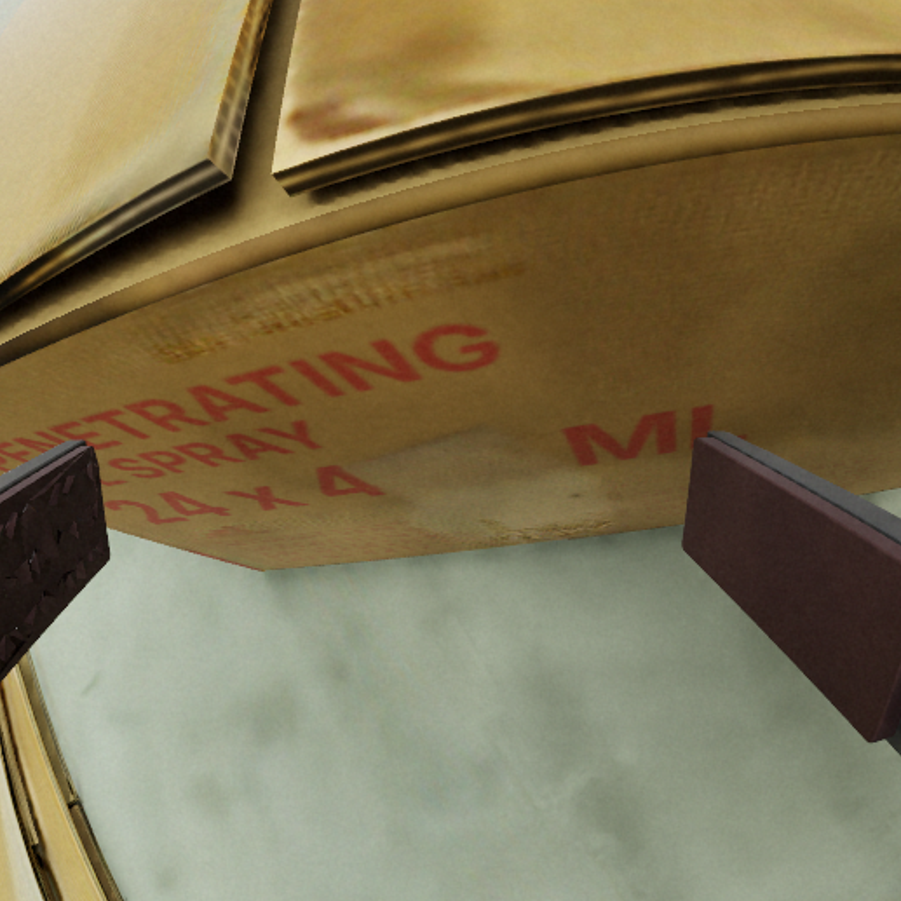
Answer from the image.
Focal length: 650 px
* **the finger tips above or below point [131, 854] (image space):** above
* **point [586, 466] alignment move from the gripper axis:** right by 0.049 meters / down by 0.014 meters
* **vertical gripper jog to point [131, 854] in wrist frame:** down by 0.257 meters
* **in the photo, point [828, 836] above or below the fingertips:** below
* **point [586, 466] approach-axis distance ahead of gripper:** 0.064 meters
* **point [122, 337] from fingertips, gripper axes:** left by 0.044 meters / up by 0.026 meters / forward by 0.007 meters
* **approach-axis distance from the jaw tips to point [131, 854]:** 0.137 meters
